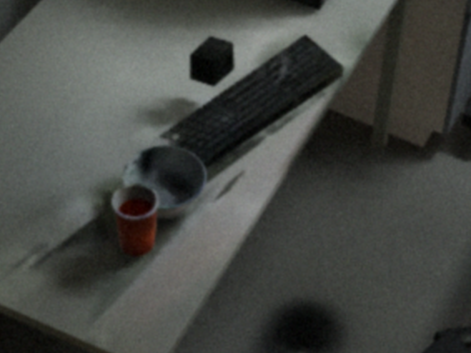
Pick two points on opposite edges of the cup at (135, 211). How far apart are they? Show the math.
Physical size: about 14.4 cm
Opposite edges: (135, 183), (135, 256)
Size in the image = 256 - 183 = 73 px
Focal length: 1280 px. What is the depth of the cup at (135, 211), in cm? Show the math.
Distance = focal length * physical size / size in the image = 1280 * 14.4 / 73 = 252.5 cm
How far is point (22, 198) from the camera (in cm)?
252.7
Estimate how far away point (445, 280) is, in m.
3.413
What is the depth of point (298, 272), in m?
3.377
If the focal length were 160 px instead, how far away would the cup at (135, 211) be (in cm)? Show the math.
Distance = focal length * physical size / size in the image = 160 * 14.4 / 73 = 31.6 cm
